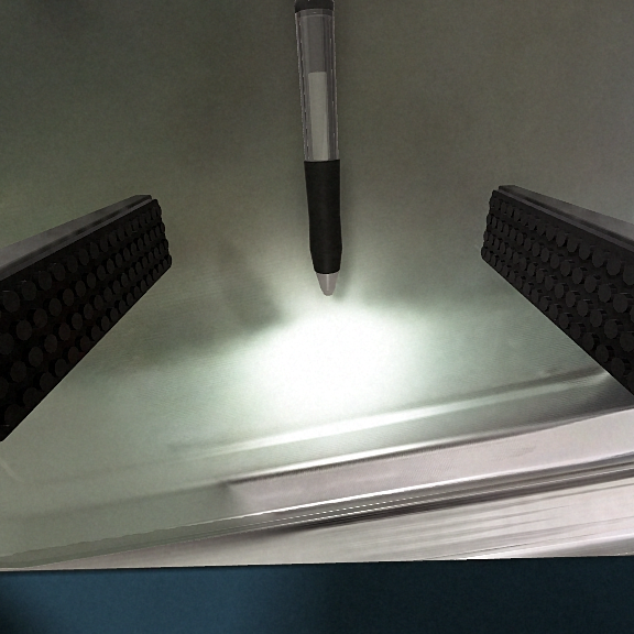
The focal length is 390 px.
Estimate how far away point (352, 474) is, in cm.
19.7
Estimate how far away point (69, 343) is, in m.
0.071
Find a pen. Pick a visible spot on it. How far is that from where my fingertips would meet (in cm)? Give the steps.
Where the fingertips would meet: pixel (324, 215), depth ≈ 12.9 cm
Pen: pixel (325, 164), depth ≈ 12.2 cm
Ahead = object depth − fingertip depth = 12.2 − 12.9 = -0.7 cm
Right of the fingertips ≈ 0.0 cm
Down from the fingertips ≈ -1.4 cm
Straight-line distance = √(ahead² + right² + down²) = √((-0.7)² + 0.0² + (-1.4)²) = 1.6 cm
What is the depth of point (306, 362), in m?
0.172
